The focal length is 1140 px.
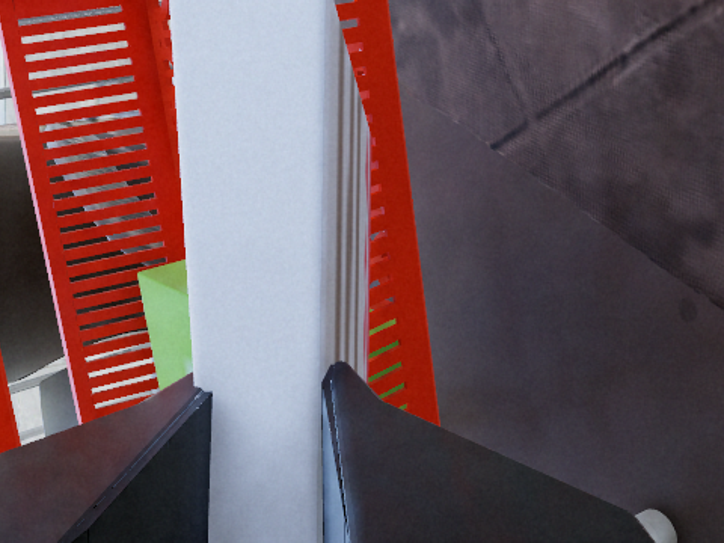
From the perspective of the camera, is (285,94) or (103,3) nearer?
(285,94)

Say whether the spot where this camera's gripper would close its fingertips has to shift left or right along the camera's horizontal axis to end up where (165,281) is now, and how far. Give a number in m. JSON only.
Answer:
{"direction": "left", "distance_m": 0.069}

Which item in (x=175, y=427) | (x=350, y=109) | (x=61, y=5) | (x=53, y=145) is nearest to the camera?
(x=175, y=427)

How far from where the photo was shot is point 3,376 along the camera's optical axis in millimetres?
302

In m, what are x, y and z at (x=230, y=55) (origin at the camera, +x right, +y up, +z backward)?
(-0.016, 0.026, -0.135)

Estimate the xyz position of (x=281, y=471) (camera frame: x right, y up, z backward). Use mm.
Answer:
(-9, -23, -132)

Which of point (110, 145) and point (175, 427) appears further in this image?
point (110, 145)

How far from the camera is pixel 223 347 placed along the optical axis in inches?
5.19

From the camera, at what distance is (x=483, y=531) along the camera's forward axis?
0.251 ft

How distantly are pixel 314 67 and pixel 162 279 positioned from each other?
1.099ft

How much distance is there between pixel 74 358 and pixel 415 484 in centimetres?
43.8

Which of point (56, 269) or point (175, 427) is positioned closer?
point (175, 427)

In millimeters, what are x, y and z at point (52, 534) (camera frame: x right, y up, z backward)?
(-22, -18, -79)

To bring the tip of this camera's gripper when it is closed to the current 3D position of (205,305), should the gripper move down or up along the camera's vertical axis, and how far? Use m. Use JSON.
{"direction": "up", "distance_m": 0.022}

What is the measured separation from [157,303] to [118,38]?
0.117 m

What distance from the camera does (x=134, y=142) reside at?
1.633ft

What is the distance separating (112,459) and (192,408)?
0.024 m

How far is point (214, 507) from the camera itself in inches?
5.13

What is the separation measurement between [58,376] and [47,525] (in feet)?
4.712

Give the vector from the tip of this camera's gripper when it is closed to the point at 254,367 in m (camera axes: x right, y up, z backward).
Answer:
(-0.002, 0.015, 0.020)

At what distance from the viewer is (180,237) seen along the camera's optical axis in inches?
20.22

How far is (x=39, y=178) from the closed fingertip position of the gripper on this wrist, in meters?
0.363

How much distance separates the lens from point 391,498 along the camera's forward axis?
0.277 feet

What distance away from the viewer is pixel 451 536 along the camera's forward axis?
0.075 metres

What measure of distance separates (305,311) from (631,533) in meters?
0.063

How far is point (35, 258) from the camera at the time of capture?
1417 millimetres

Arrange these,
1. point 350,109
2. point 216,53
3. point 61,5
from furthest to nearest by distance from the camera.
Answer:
1. point 61,5
2. point 350,109
3. point 216,53
